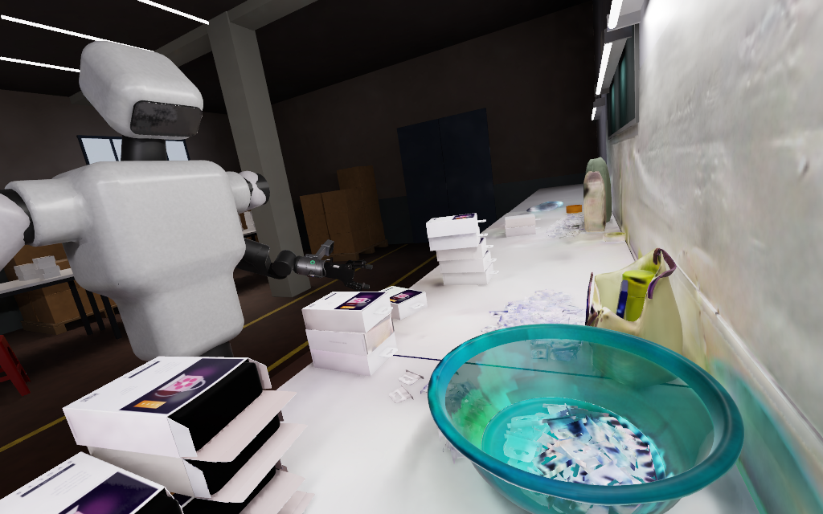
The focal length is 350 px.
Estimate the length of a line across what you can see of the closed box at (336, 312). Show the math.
Real size ≈ 20.3 cm
Edges: (302, 312), (390, 312)
Apparent size = 390 - 302 = 88 px
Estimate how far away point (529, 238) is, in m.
1.88
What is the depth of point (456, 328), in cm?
91.6
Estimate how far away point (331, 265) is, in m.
1.10
